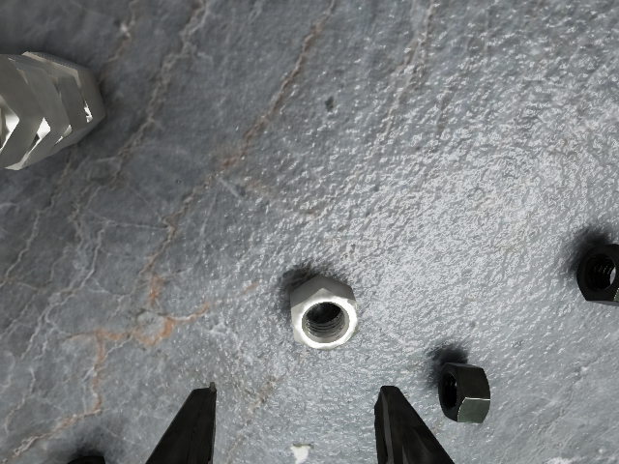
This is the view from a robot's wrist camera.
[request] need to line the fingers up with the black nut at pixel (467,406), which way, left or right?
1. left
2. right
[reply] 2.
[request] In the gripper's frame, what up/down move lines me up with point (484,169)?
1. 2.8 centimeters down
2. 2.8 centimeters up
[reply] 2.
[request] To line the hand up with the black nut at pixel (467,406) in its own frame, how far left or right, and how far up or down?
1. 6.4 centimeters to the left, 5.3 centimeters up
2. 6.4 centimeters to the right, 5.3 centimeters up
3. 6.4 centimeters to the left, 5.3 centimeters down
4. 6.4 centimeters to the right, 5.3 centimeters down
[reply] 4.
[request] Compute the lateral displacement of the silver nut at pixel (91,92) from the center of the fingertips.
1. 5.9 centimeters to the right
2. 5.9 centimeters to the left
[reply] 2.
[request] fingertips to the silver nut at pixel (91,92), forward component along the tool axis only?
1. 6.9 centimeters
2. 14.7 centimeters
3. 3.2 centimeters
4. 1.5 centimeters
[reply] 1.
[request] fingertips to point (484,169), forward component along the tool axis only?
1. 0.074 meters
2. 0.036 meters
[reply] 1.
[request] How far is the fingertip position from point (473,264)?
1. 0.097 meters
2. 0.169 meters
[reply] 1.
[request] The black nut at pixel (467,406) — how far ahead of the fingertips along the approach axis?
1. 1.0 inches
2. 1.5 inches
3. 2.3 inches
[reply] 2.
